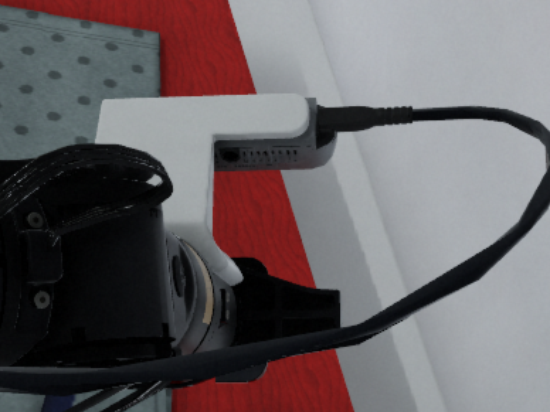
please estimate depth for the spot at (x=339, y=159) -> 34.4 in.
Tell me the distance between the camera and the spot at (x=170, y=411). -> 23.5 in.
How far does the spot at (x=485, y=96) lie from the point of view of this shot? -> 27.6 in.
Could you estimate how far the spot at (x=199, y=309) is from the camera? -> 15.5 in.
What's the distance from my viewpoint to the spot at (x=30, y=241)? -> 11.6 in.
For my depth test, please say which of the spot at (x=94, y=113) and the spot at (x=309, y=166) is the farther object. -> The spot at (x=94, y=113).
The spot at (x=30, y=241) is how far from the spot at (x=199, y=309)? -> 4.3 in.
